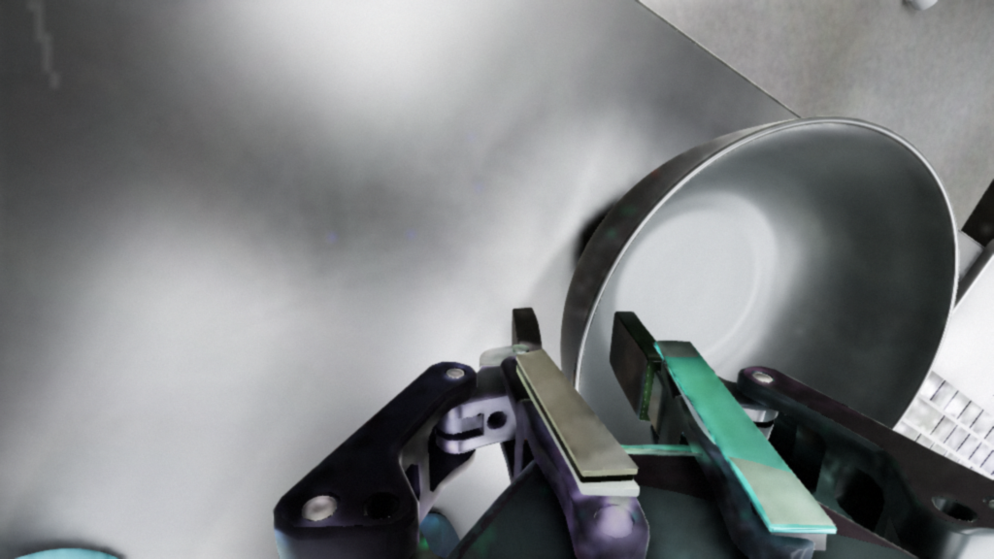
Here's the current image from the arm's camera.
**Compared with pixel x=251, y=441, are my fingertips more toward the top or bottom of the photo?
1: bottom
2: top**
2

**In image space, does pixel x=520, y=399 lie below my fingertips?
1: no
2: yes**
2

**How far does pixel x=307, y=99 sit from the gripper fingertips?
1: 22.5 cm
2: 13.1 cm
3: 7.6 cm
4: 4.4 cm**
2

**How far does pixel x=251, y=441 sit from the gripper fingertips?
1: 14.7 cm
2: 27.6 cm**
1

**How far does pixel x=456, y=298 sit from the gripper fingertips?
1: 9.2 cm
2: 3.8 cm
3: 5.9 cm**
3

